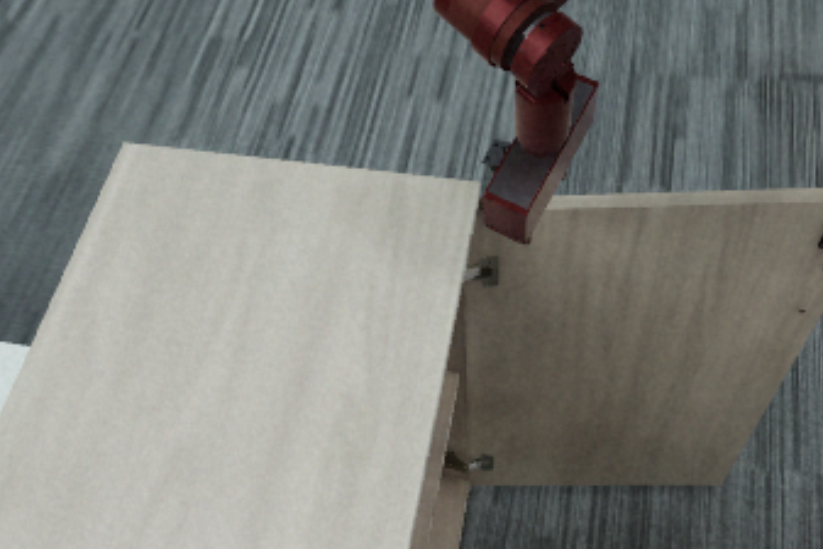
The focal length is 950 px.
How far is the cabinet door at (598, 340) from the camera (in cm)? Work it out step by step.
True size ≈ 43.8 cm
Edge pixels: (466, 345), (807, 334)
Size in pixels = √((807 - 466)² + (345 - 334)²) = 341 px
Distance from the camera = focal length · true size / size in pixels = 950 · 43.8 / 341 = 122.0 cm
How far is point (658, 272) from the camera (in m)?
1.11
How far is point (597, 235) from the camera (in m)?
1.05
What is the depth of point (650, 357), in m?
1.28
